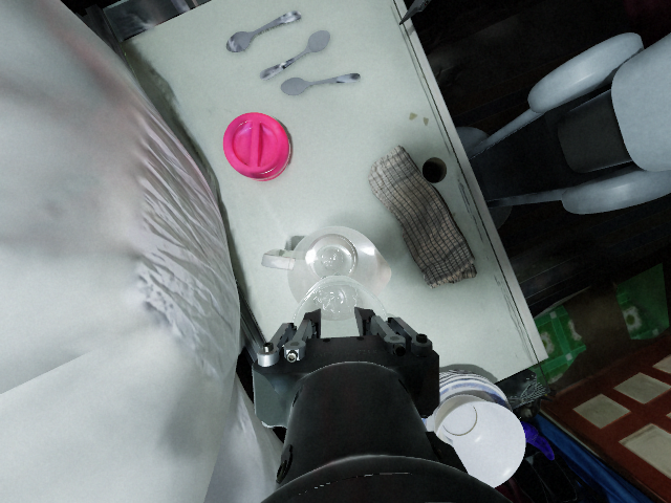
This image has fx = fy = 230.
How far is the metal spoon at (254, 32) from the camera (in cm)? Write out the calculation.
Real size ≈ 17.4 cm
Endpoints: (226, 49), (295, 10)
Size in the image = √((295 − 226)² + (49 − 10)²) = 79 px
Depth = focal length × real size ÷ size in the image = 230 × 17.4 ÷ 79 = 50.7 cm
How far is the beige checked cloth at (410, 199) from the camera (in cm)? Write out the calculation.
Real size ≈ 35.3 cm
Endpoints: (384, 155), (458, 281)
Size in the image = √((458 − 384)² + (281 − 155)²) = 146 px
Depth = focal length × real size ÷ size in the image = 230 × 35.3 ÷ 146 = 55.6 cm
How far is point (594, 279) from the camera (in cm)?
138.1
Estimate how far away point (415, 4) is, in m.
0.37
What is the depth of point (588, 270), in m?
1.38
